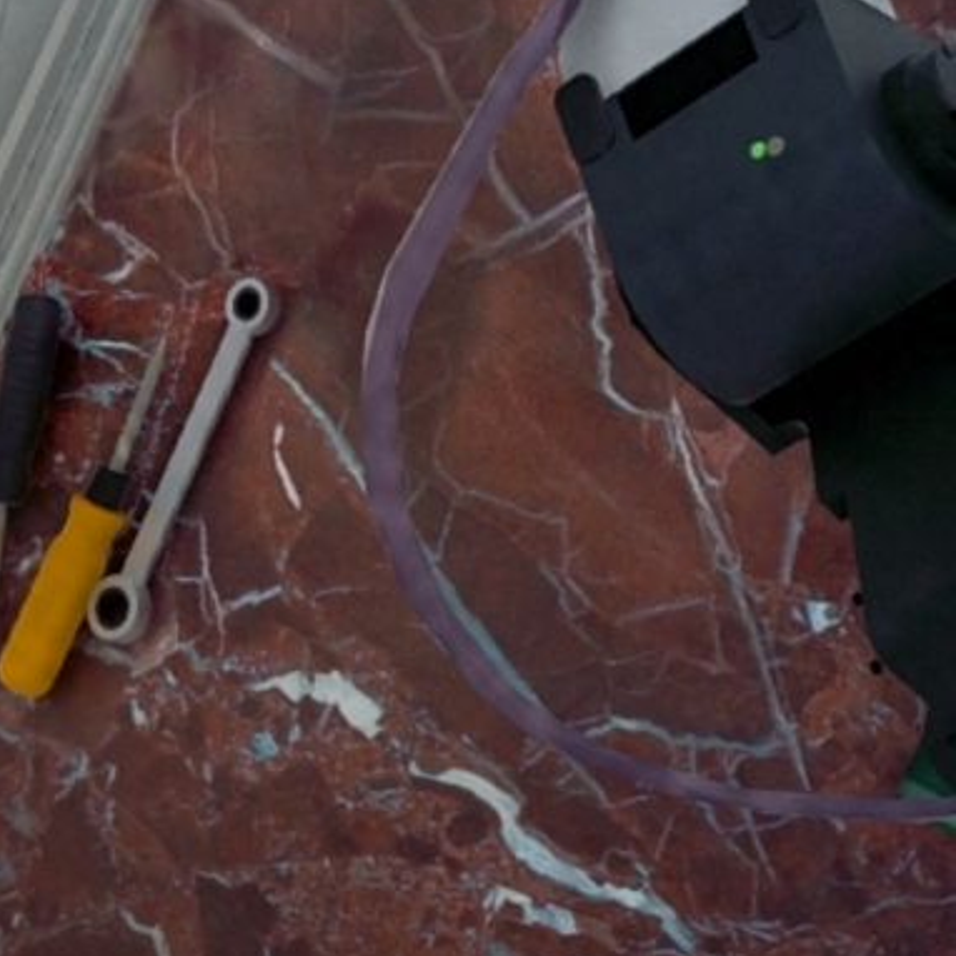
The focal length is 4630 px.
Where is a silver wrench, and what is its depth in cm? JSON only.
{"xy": [128, 586], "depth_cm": 164.8}
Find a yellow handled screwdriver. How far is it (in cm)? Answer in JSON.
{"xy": [73, 546], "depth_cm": 165.3}
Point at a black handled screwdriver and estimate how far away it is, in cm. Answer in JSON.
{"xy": [16, 401], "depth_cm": 167.9}
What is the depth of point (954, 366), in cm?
99.2
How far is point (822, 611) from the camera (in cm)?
149.0
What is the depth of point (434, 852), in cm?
156.7
